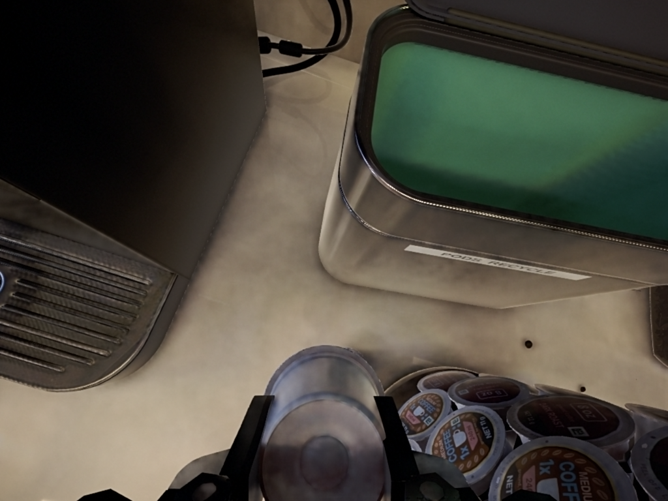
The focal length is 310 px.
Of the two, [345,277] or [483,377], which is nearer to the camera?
[483,377]

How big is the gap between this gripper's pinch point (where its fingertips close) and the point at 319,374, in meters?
0.021

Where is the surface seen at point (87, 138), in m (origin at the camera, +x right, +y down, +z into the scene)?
(-0.114, -0.052, 0.146)

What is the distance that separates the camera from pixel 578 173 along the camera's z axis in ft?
0.927

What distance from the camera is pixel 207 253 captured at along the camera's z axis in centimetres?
33.4

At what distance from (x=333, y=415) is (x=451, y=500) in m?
0.035

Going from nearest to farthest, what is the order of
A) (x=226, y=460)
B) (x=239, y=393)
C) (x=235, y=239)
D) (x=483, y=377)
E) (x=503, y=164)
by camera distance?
1. (x=226, y=460)
2. (x=483, y=377)
3. (x=503, y=164)
4. (x=239, y=393)
5. (x=235, y=239)

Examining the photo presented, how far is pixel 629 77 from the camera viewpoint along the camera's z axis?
18.7 cm

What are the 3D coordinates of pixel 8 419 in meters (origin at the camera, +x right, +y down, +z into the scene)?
(-0.284, 0.148, 0.275)

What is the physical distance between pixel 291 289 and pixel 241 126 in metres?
0.176

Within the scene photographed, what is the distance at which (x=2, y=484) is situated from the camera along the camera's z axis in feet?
0.861

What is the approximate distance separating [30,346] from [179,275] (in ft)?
0.394

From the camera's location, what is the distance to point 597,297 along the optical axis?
37.8 cm

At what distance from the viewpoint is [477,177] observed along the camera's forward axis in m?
0.297

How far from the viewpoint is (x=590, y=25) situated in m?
0.170

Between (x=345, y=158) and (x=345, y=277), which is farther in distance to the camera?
(x=345, y=277)

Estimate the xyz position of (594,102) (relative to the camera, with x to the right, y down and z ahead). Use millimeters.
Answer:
(171, -97, 207)

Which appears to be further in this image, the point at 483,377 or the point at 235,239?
the point at 235,239

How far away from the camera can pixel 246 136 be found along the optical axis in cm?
34.7

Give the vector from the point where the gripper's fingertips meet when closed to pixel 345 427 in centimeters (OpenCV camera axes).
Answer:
(0.7, -1.2, -2.6)

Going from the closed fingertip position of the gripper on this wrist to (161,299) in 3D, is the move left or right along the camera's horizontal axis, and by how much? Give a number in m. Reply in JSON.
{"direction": "left", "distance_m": 0.148}

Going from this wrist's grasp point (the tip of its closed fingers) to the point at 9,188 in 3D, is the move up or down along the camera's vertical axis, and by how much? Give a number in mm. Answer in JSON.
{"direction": "up", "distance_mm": 87}

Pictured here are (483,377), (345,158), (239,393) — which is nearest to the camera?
(345,158)

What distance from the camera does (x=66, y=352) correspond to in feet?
0.840

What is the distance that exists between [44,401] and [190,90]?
0.984 feet

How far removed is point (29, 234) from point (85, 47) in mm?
233

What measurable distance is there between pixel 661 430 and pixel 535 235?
86mm
